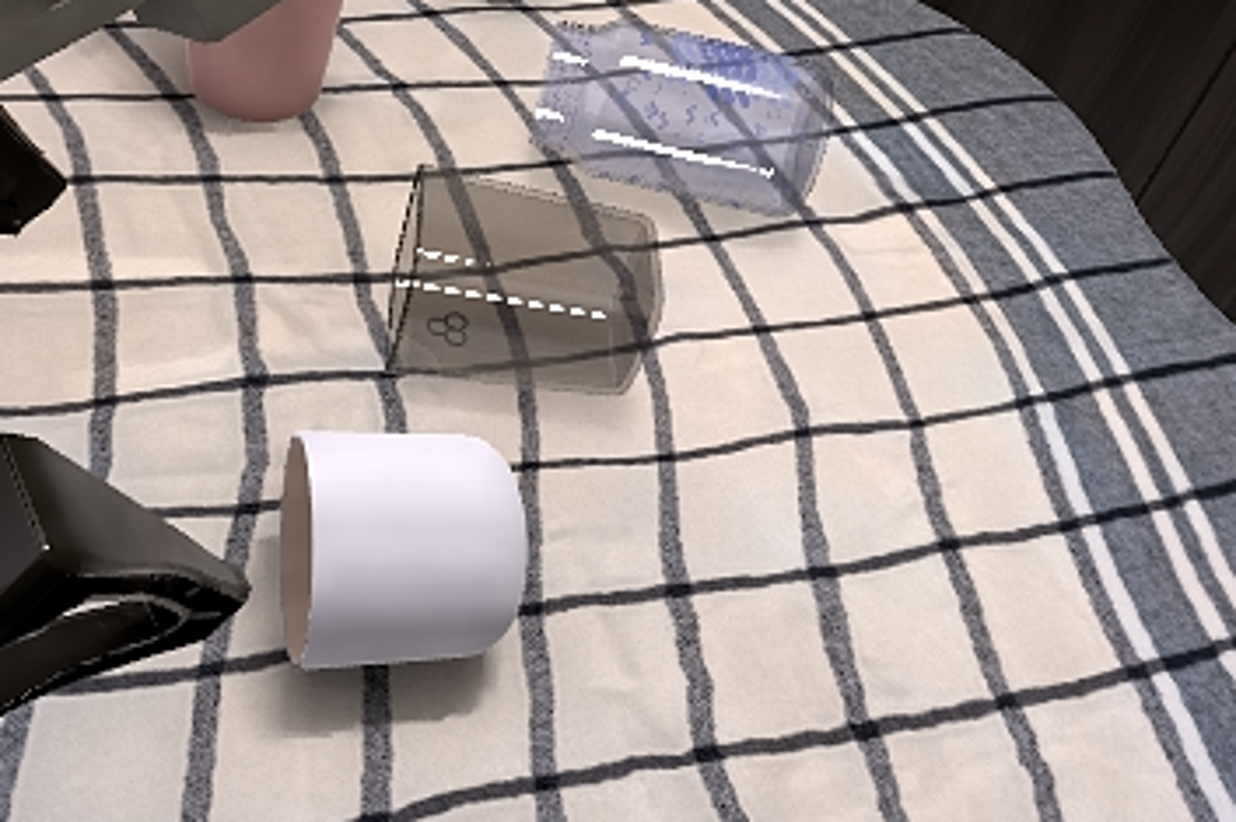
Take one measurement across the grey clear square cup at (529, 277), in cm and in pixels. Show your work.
Real size ≈ 7.1 cm
Edges: (514, 384), (541, 193)
Size in the image = sqrt((541 - 514)^2 + (384 - 193)^2) = 193 px
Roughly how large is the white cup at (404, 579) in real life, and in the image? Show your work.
Real size ≈ 6.4 cm
Edges: (404, 434), (404, 660)
Size in the image = 660 - 434 = 226 px
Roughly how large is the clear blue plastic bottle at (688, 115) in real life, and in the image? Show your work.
Real size ≈ 12.1 cm
Edges: (542, 82), (825, 146)
Size in the image = sqrt((825 - 542)^2 + (146 - 82)^2) = 290 px
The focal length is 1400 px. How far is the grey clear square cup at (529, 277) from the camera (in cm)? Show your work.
Distance = focal length * real size / size in the image = 1400 * 7.1 / 193 = 51.5 cm
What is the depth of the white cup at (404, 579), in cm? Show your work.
Distance = focal length * real size / size in the image = 1400 * 6.4 / 226 = 39.6 cm
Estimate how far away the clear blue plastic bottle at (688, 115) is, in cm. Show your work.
Distance = focal length * real size / size in the image = 1400 * 12.1 / 290 = 58.4 cm
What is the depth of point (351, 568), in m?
0.38
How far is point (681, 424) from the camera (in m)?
0.53
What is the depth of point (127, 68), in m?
0.63
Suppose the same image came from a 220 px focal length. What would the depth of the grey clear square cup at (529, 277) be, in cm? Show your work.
Distance = focal length * real size / size in the image = 220 * 7.1 / 193 = 8.1 cm
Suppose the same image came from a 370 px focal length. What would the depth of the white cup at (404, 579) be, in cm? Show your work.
Distance = focal length * real size / size in the image = 370 * 6.4 / 226 = 10.5 cm
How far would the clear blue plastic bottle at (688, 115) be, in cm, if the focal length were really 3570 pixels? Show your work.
Distance = focal length * real size / size in the image = 3570 * 12.1 / 290 = 149.0 cm
